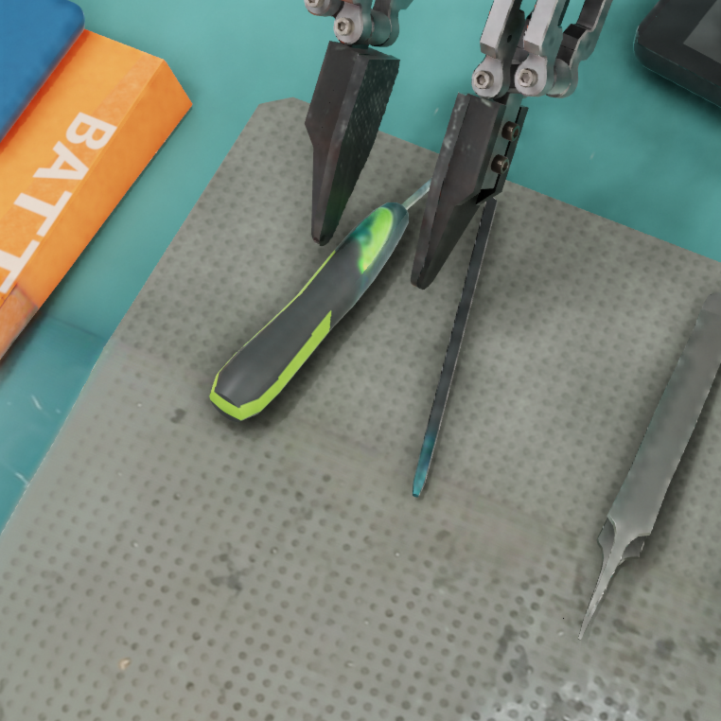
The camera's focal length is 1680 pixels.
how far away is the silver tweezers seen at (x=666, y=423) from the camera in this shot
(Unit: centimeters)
About 50.0 centimeters.
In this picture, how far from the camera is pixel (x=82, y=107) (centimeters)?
Around 53.8 centimeters.
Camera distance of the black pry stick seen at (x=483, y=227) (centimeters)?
The camera is 54.0 centimeters from the black pry stick seen at (x=483, y=227).
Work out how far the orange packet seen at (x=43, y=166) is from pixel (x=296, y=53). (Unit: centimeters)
Straight line: 10.5 centimeters.
